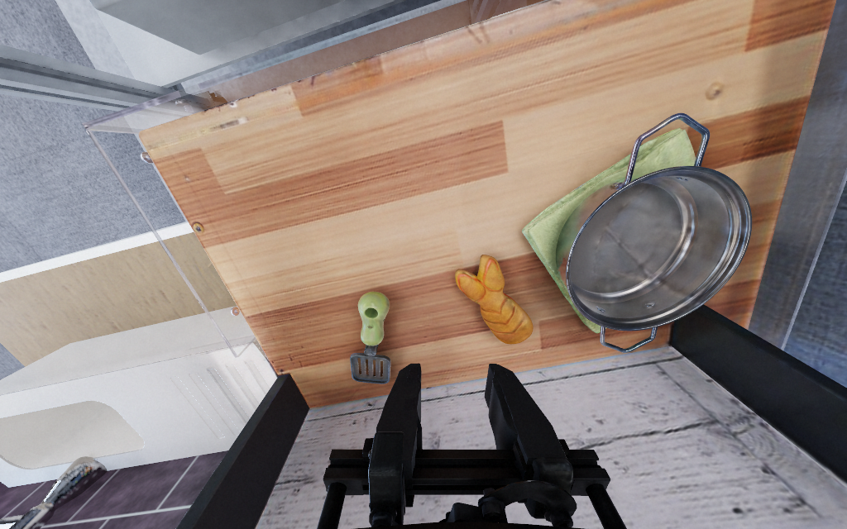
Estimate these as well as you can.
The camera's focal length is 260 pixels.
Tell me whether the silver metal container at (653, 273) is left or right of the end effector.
Right
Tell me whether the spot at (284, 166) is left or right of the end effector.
Left
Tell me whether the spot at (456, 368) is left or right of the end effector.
Right
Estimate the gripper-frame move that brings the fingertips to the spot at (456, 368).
Right 0.5 inches, down 2.6 inches, forward 3.1 inches
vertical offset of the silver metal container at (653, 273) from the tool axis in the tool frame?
Up 1.2 inches
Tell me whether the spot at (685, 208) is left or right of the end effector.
Right
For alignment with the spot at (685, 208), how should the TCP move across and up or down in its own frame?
Right 6.1 inches, up 3.0 inches
